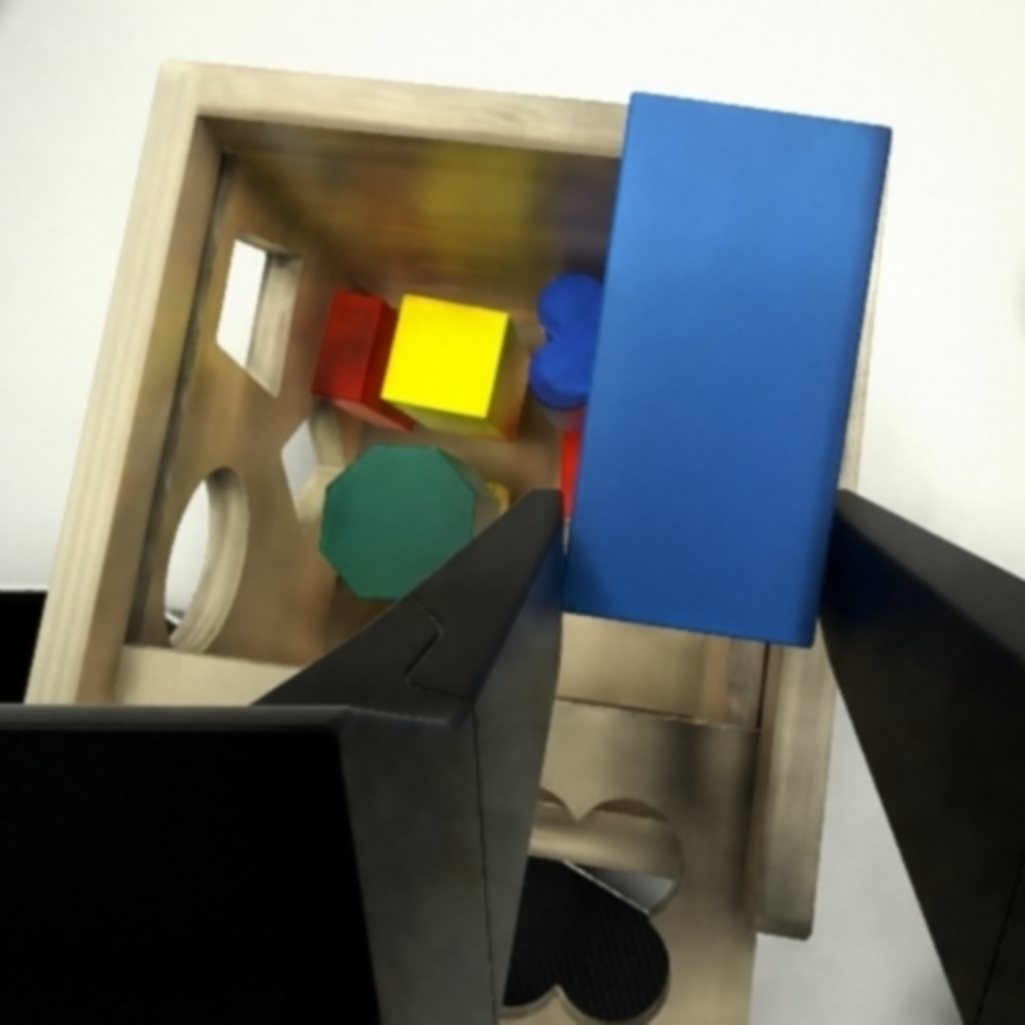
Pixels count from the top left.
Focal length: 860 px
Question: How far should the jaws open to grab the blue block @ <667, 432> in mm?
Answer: My estimate is 30 mm.

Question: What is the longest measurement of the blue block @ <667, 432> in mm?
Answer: 60 mm end to end.

